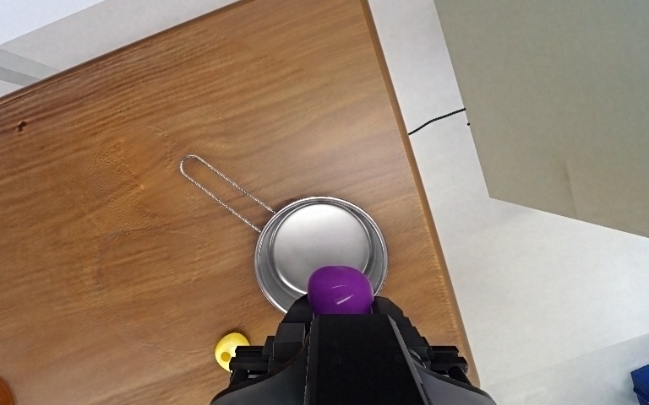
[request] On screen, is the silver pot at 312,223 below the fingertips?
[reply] No.
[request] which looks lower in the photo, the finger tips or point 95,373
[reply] In the photo, point 95,373 appears lower than the finger tips.
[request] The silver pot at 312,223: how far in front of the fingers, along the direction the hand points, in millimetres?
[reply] Looks like 62 millimetres.
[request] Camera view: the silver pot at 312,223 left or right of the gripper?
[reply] I'm going with left.
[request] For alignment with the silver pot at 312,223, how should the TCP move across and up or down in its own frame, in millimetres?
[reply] It's 20 millimetres left and 39 millimetres up.
